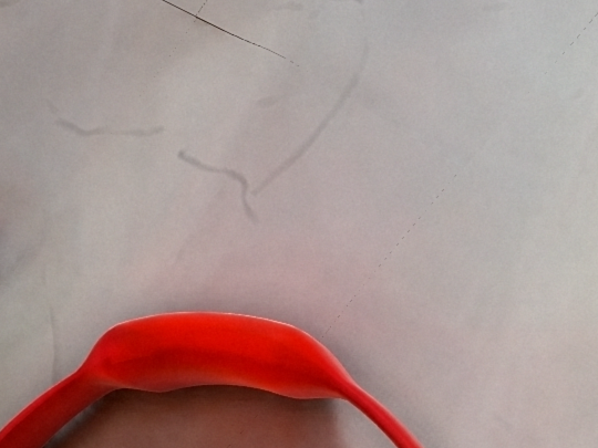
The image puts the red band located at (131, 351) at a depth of 110 mm.
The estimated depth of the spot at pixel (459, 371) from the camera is 122 mm.
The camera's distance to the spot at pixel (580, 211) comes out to 126 mm.
